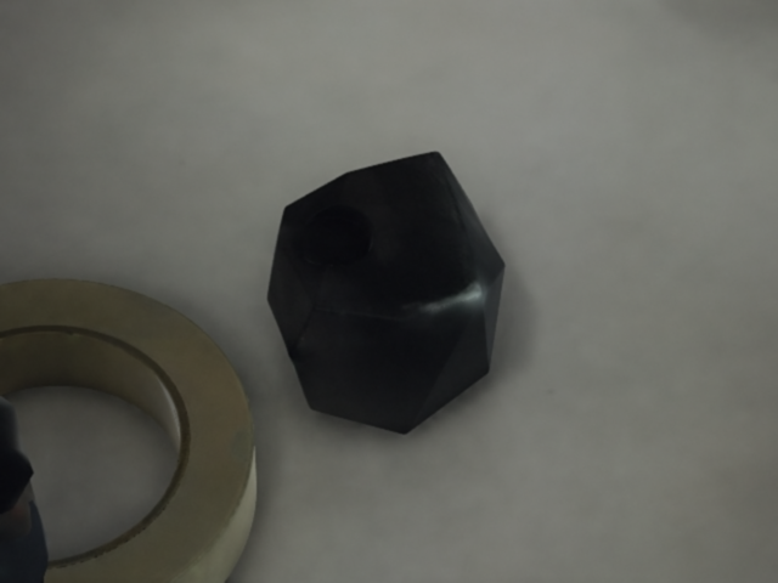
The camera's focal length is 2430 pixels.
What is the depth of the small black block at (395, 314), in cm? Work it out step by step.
True size ≈ 7.2 cm
Edges: (323, 184), (445, 405)
Apparent size = √((445 − 323)² + (405 − 184)²) = 252 px
Distance = focal length × true size ÷ apparent size = 2430 × 7.2 ÷ 252 = 69.4 cm
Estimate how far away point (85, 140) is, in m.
0.764
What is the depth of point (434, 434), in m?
0.698
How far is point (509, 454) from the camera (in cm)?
69.4
